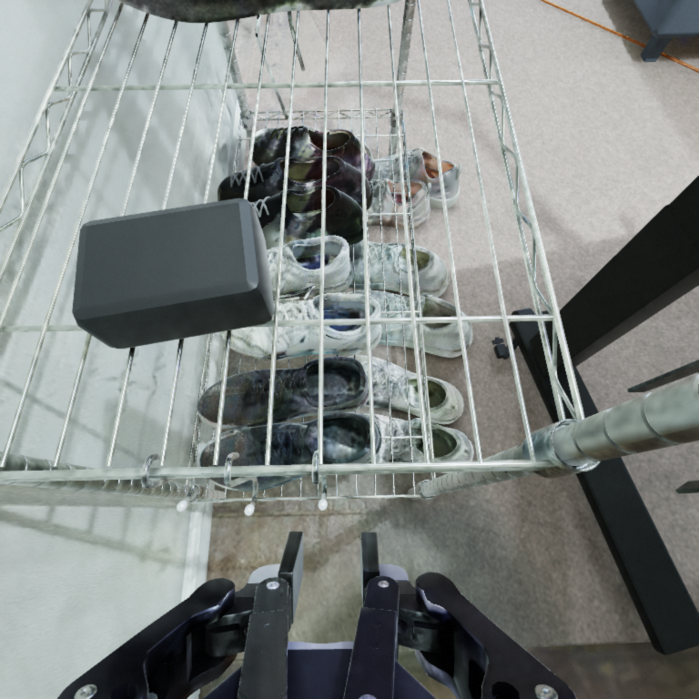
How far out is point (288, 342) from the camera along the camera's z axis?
65.3 cm

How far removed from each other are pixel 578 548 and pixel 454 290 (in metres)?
0.704

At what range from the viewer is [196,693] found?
2.061 ft

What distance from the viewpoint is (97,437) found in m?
0.439

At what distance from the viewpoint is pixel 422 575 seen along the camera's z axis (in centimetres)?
14.8

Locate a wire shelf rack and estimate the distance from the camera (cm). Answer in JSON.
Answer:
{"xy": [661, 424], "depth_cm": 14.3}

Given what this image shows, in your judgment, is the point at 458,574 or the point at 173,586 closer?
the point at 173,586

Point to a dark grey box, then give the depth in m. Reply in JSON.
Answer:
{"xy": [146, 305], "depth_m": 0.207}

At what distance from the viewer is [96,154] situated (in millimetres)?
460

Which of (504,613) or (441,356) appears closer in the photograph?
(504,613)

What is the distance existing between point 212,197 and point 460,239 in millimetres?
607

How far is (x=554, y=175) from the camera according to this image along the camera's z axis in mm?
1074

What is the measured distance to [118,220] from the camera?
0.228 m

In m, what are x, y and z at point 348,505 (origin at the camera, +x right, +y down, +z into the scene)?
(-0.003, 0.301, 0.745)

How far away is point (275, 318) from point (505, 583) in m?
0.704

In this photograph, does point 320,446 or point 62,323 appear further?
point 62,323

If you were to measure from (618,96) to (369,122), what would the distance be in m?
0.782

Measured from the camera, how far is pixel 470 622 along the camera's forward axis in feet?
0.412

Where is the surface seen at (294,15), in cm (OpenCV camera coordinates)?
(-19.8, -119.7, 138.5)
